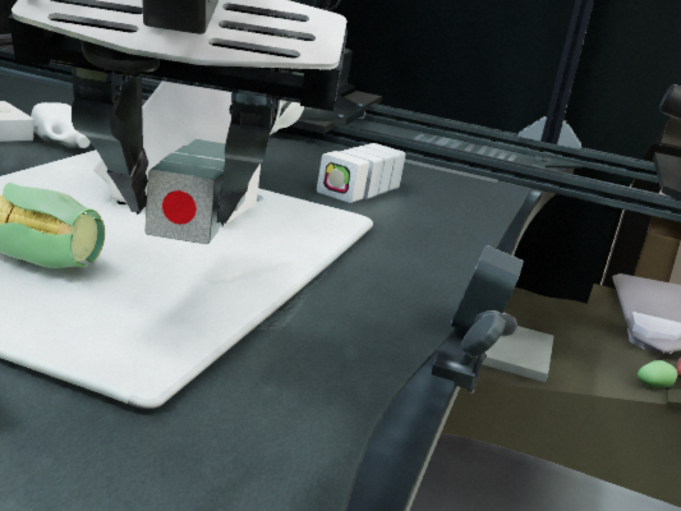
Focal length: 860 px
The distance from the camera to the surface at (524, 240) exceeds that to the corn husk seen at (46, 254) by 69 centimetres.
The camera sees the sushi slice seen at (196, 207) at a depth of 46 centimetres.
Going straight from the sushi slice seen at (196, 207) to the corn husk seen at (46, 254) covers 10 centimetres.
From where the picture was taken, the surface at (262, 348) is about 47 centimetres away.
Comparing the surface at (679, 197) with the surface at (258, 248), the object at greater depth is the surface at (679, 197).
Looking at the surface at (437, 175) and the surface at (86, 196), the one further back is the surface at (437, 175).
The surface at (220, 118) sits 59 centimetres from the camera.
